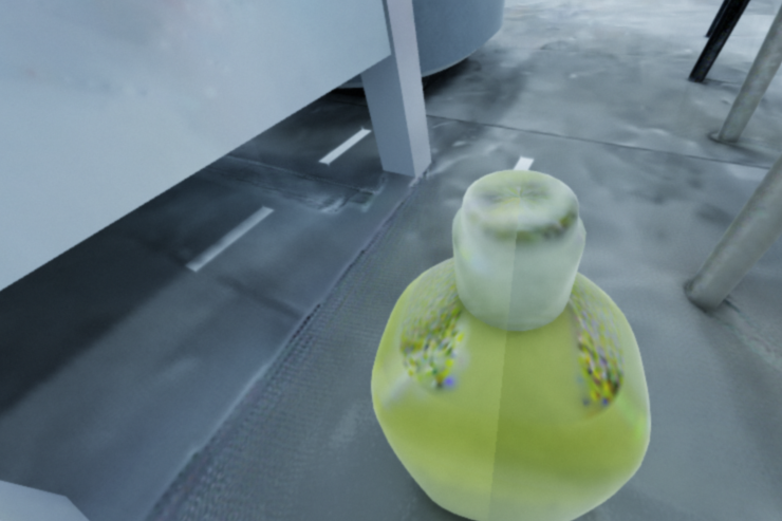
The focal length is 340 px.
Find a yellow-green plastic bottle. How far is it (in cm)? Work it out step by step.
Position in the image: (523, 456)
Opposite edges: (371, 380), (649, 413)
Apparent size = √((649 − 371)² + (413 − 380)²) = 280 px
Physical size ≈ 8.6 cm
Depth = focal length × physical size / apparent size = 340 × 8.6 / 280 = 10.4 cm
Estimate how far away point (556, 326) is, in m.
0.09
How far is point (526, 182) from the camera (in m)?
0.08
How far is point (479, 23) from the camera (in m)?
0.58
